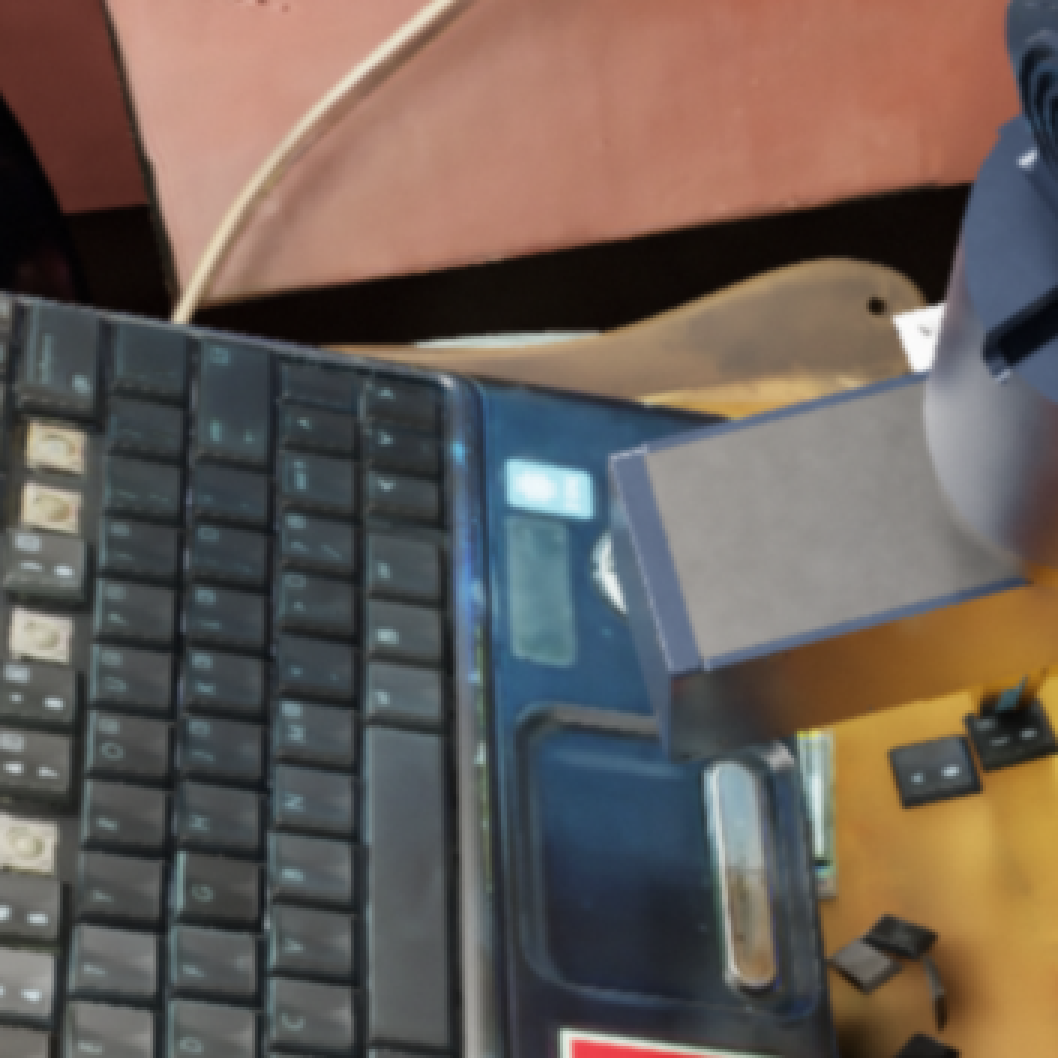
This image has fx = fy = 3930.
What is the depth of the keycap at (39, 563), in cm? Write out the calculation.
Actual size ~ 1.8 cm
Endpoints: (3, 558), (92, 572)
Apparent size = sqrt((92 - 3)**2 + (572 - 558)**2) = 90 px
Depth = focal length * actual size / apparent size = 3930 * 1.8 / 90 = 78.6 cm
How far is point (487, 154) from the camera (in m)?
1.215
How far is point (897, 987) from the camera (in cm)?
81.6
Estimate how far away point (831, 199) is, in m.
1.227
